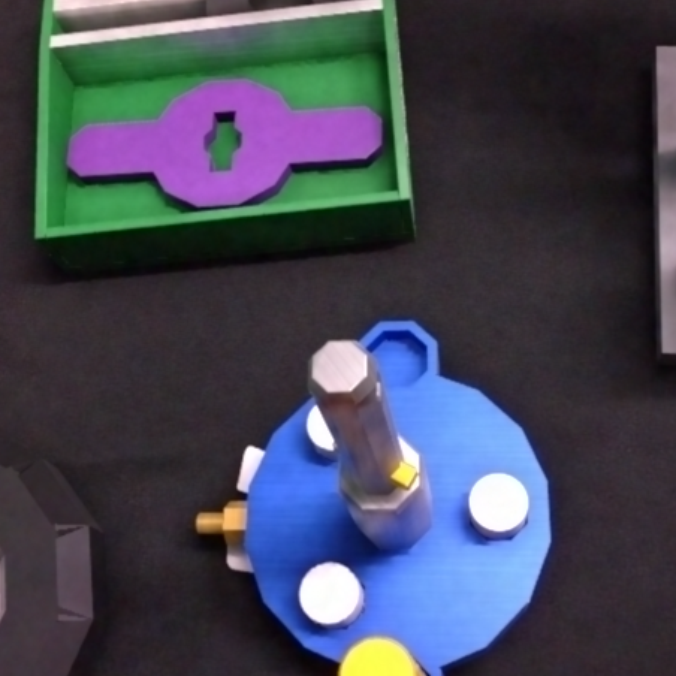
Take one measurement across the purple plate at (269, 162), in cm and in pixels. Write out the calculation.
Real size ≈ 12.4 cm
Edge pixels: (67, 161), (382, 127)
Apparent size = √((382 − 67)² + (161 − 127)²) = 317 px
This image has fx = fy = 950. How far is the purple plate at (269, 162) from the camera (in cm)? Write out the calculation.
Distance = focal length × real size ÷ apparent size = 950 × 12.4 ÷ 317 = 37.2 cm
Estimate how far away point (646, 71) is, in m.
0.393
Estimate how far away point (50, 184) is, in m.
0.361
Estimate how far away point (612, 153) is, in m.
0.380
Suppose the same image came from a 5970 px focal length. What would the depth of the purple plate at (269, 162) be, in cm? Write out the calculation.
Distance = focal length × real size ÷ apparent size = 5970 × 12.4 ÷ 317 = 233.5 cm
